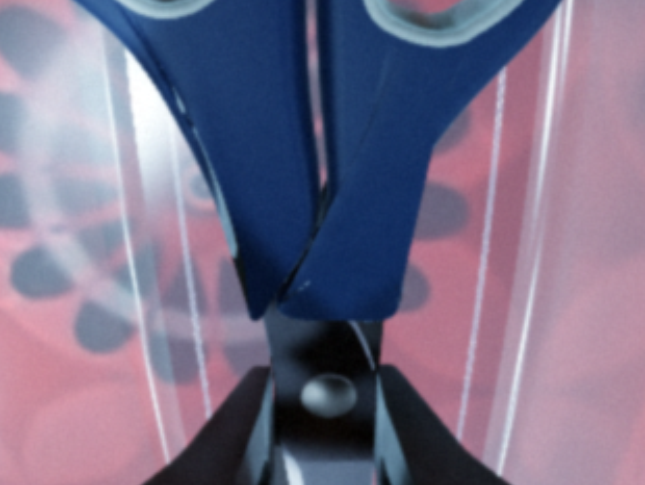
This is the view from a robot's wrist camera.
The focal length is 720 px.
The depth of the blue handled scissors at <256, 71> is 8.0 cm.
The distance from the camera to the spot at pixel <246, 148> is 8.5 cm.
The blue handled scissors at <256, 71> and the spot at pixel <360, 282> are 3.2 cm apart.
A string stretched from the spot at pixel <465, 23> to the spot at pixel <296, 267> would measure 4.0 cm.
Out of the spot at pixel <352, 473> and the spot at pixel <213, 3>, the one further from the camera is the spot at pixel <352, 473>.
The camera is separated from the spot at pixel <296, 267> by 9.8 cm.
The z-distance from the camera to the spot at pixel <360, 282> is 9.5 cm.
